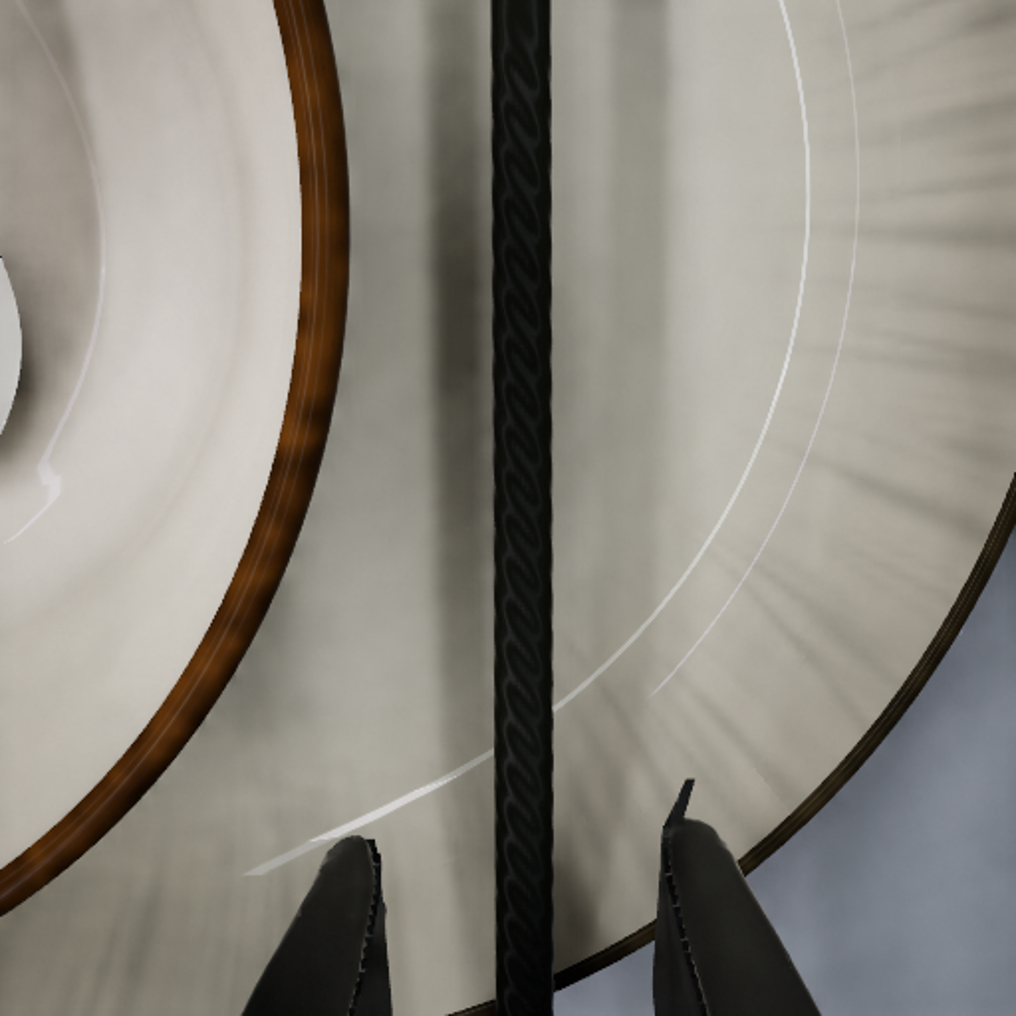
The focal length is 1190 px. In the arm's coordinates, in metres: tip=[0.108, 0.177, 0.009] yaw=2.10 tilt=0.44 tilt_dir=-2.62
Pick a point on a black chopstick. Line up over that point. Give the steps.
Black chopstick: pixel (534, 719)
Where the gripper would land: (522, 784)
Offset right in the image: about 0.001 m
Offset up in the image: about 0.008 m
Image right, in the arm's axes = (cos(yaw), sin(yaw)) = (cos(2.10), sin(2.10)) = (-0.505, 0.863)
Image up, in the arm's axes = (-sin(yaw), cos(yaw)) = (-0.863, -0.505)
Move = offset right * image right + offset up * image up = 0.001 * (-0.505, 0.863) + 0.008 * (-0.863, -0.505) = (-0.007, -0.003) m
Goal = tip + move = (0.108, 0.177) + (-0.007, -0.003) = (0.101, 0.174) m
Length of the move = sqrt((-0.007)^2 + (-0.003)^2) = 0.008 m
Lined up to begin with (within 0.02 m)? 0.008 < 0.02, so yes
